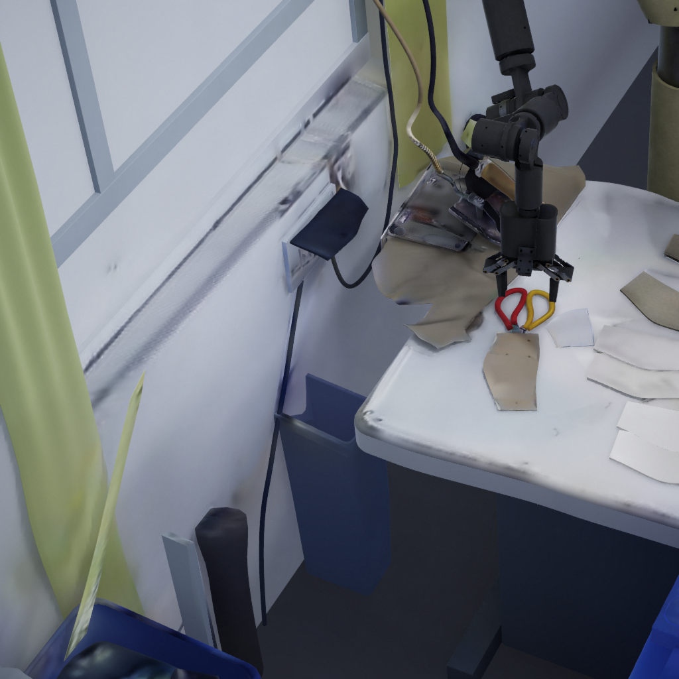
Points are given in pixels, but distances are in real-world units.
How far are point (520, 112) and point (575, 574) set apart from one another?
2.901 ft

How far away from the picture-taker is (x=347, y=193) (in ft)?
10.963

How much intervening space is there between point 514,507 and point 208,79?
95.9cm

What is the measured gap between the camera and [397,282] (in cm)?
329.6

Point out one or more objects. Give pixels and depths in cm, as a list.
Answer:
- tan cloth (436,285): 322.7 cm

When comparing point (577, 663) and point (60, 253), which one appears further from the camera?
point (577, 663)

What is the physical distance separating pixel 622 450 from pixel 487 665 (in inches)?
32.45

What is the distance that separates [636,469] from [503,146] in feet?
1.885

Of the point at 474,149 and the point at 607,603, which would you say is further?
the point at 607,603

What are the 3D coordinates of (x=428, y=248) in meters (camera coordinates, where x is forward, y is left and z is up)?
(3.289, -0.170, 0.174)

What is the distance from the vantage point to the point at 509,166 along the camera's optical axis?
11.407ft

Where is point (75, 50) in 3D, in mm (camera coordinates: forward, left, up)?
(2650, 408, 447)

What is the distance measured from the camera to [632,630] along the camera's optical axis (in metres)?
3.233

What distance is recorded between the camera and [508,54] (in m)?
3.087

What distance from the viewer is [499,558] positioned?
329.2 centimetres

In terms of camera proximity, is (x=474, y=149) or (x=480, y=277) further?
(x=480, y=277)

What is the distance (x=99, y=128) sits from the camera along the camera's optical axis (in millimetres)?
2768

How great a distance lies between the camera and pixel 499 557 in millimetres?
3289
